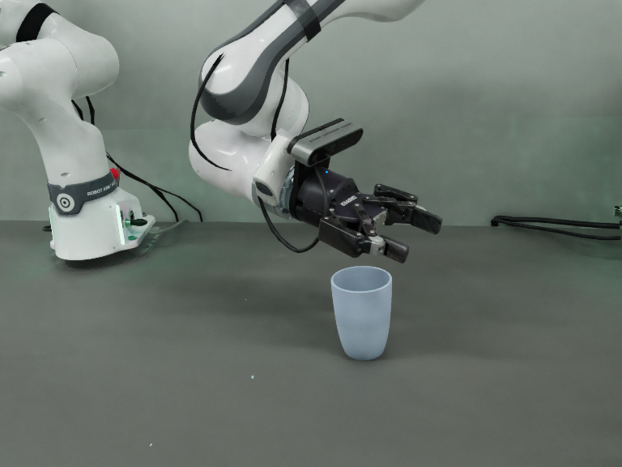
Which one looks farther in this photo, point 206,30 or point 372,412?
point 206,30

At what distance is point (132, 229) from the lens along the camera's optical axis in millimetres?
1269

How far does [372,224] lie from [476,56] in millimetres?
531

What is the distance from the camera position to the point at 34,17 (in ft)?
3.629

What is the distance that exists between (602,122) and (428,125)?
29.6 centimetres

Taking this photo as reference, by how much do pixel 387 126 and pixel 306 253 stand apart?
29.0 cm

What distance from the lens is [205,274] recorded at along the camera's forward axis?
44.82 inches

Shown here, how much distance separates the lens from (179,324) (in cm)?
97.5

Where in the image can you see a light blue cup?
(358, 319)

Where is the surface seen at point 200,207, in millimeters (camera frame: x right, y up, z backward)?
(-240, 55, -1405)

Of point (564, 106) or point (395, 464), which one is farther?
point (564, 106)

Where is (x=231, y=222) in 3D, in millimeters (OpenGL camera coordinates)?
(-169, 23, -1376)

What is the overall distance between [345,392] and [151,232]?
2.002 ft

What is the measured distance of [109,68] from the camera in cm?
116.7

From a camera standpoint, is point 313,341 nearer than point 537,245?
Yes

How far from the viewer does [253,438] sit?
722 mm

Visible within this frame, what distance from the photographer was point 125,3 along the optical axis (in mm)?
1273

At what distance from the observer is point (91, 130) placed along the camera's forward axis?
1.143m
